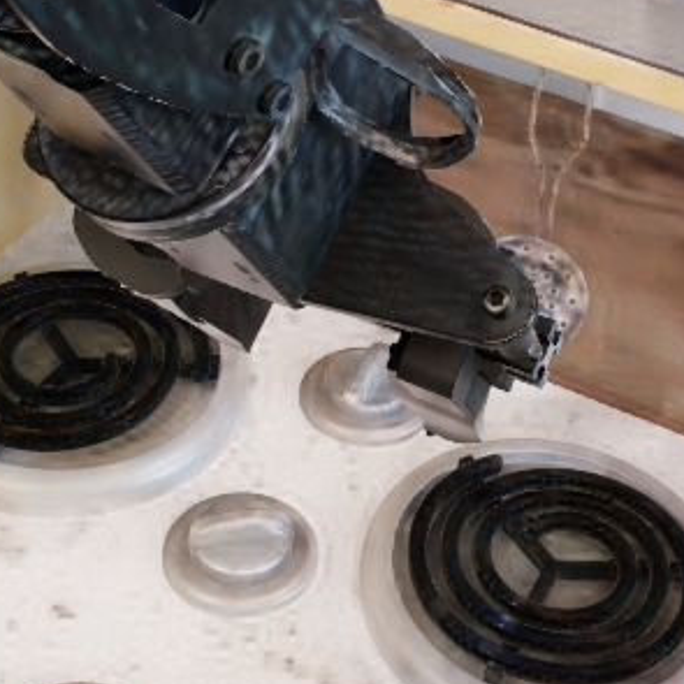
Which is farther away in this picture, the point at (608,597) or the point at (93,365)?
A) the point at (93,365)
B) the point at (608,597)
A) the point at (93,365)
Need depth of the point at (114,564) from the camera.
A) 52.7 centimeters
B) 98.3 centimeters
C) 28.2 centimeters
A) 52.7 centimeters
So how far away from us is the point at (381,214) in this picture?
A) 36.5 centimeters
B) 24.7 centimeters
B) 24.7 centimeters
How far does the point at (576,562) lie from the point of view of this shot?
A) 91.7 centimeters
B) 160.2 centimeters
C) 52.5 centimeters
C) 52.5 centimeters
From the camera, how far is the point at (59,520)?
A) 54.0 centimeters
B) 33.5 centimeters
A) 54.0 centimeters
